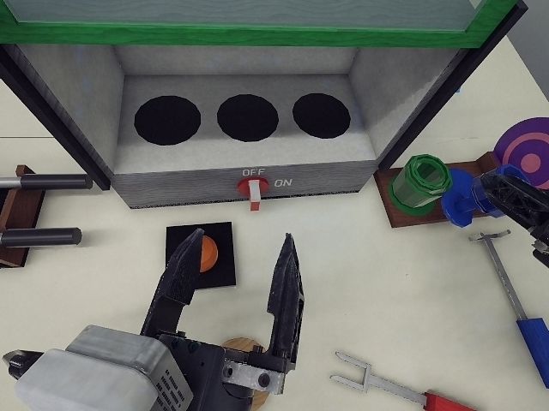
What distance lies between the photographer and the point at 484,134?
1.554 ft

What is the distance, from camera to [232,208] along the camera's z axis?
1.211ft

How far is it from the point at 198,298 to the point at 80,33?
0.26m

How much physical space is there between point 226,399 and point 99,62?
0.30 m

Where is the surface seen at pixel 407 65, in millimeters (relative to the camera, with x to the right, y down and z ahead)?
(120, -126, 259)

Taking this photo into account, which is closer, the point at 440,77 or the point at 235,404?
the point at 235,404

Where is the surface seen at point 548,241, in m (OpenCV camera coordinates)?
(0.196, 0.026, 0.207)

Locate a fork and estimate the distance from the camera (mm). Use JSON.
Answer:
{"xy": [431, 402], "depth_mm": 289}

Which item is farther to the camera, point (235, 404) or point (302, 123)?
point (302, 123)

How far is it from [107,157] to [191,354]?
209 millimetres

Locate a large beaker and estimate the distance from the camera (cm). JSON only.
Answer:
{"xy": [414, 199], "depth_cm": 36.2}

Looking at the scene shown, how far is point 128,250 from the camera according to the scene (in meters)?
0.33

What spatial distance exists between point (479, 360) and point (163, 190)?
40.1 centimetres

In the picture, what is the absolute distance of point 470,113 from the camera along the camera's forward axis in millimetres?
491

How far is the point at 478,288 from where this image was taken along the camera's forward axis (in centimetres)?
36.0

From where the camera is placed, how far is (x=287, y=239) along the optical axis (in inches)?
7.38

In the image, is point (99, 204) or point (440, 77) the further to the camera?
point (99, 204)

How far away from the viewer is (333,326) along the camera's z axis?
1.056ft

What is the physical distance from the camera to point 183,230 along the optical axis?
34.0 cm
